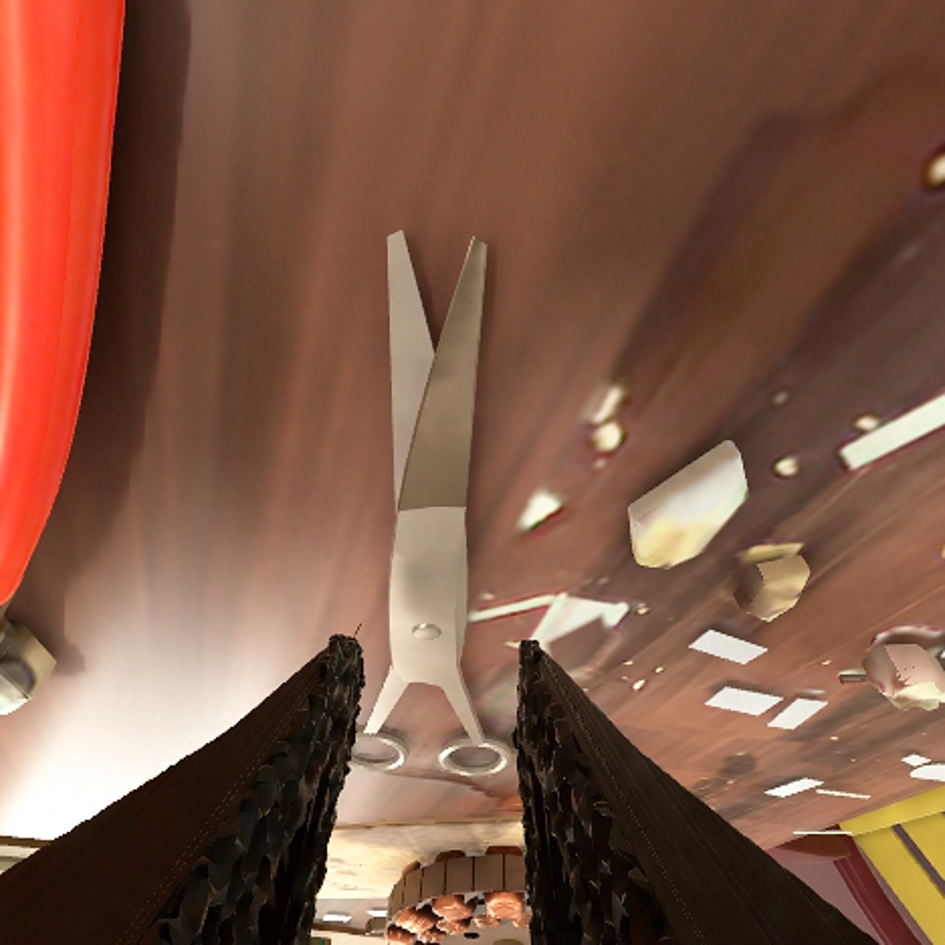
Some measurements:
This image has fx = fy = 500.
### How far up or down in the gripper frame must the TCP shift to be aligned with the small irregular chunk at [903, 681]? Give it in centimeters. Tell me briefly.
Estimate: 2.5 centimeters down.

### What left-right and up-down translation of the end effector aligns it with the silver steel scissors at [416, 580], leaving depth alone? Give it in centimeters. Tell me briefly.
Adjust 0.6 centimeters to the left and 0.7 centimeters up.

### Which is closer to the gripper's fingertips, the spot at pixel [895, 649] or the white offcut at [746, 653]? Tell me briefly.
Go with the white offcut at [746, 653].

### To line the hand up with the spot at pixel [445, 528], how far left or right, and how far up or down? Give it in centimeters. Tell me briefly.
That's 0.1 centimeters to the right and 2.3 centimeters up.

### Must the end effector translate rightward to align with the small irregular chunk at [903, 681]? (Y/N)
Y

### Along the gripper's axis, how far is the small irregular chunk at [903, 681] ahead of the jaws? Give it in centimeters. Tell me briefly.
2.2 centimeters or so.

### Need depth of the silver steel scissors at [416, 580] from the camera. Give it in centimeters. Tell me briefly.
Maybe 11.1 centimeters.

